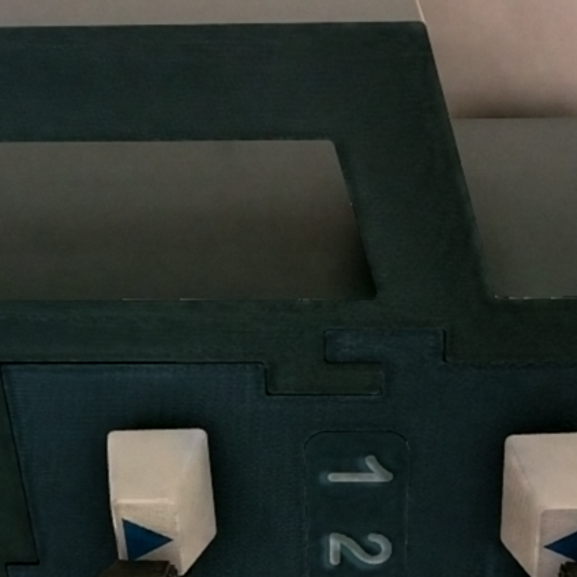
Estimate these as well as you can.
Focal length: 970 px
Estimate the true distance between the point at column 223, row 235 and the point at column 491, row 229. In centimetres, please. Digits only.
4.1
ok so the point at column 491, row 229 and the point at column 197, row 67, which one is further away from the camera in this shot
point at column 491, row 229
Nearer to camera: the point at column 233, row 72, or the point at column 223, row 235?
point at column 233, row 72
